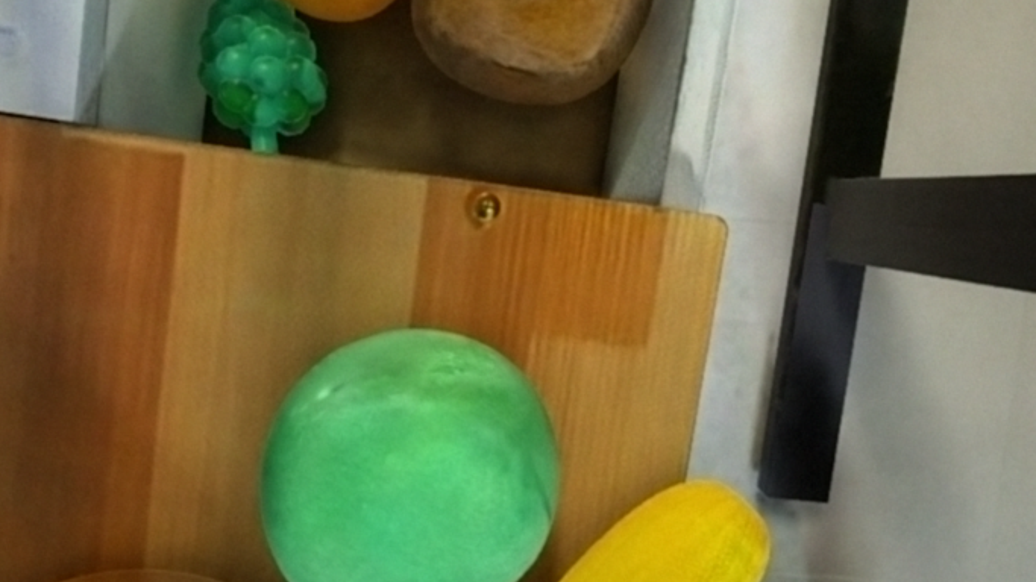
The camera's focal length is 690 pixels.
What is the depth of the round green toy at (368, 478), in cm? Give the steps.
Physical size: about 5.5 cm
Opposite edges: (260, 478), (557, 478)
Apparent size = 557 - 260 = 297 px
Distance from the camera = focal length * physical size / apparent size = 690 * 5.5 / 297 = 12.8 cm
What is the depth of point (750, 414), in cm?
77.3
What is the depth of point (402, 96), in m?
0.258
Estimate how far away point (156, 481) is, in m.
0.178
